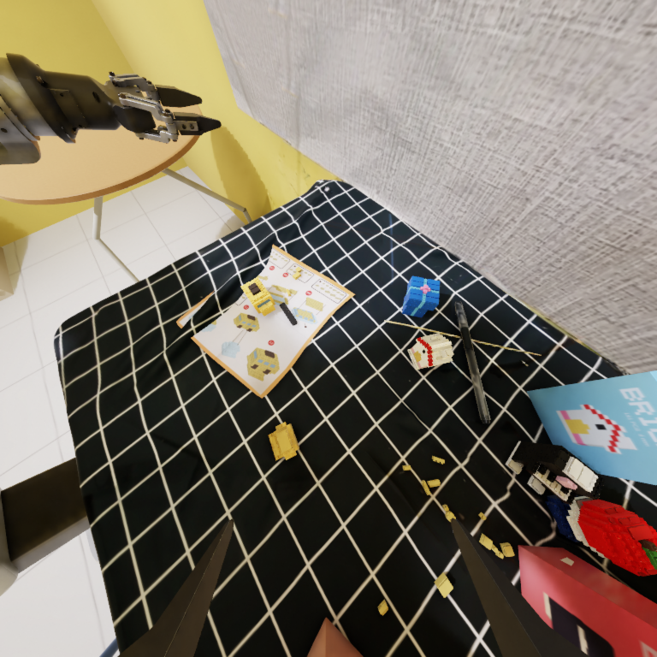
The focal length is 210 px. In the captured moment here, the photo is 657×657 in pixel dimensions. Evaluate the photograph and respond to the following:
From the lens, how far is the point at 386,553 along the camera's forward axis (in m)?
0.194

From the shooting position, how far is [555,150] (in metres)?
0.198

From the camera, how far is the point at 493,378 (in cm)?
25.7

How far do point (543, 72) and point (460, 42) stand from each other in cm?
8.6

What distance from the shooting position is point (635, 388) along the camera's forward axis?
160 mm

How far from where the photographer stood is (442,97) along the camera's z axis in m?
0.238

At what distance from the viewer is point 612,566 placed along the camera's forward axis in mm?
184

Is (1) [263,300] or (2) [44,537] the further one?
(2) [44,537]

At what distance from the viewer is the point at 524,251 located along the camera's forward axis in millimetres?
266

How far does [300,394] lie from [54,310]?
1812 millimetres

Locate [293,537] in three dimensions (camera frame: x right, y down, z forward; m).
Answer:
(-0.033, 0.202, 0.200)

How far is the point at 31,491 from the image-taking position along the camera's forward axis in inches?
16.01

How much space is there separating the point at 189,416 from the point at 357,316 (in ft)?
0.806

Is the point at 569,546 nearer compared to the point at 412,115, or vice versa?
the point at 569,546

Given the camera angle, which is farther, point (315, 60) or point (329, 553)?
point (315, 60)

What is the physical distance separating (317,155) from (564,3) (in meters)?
0.399

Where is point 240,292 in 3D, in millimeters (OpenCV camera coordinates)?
(-133, -55, 315)
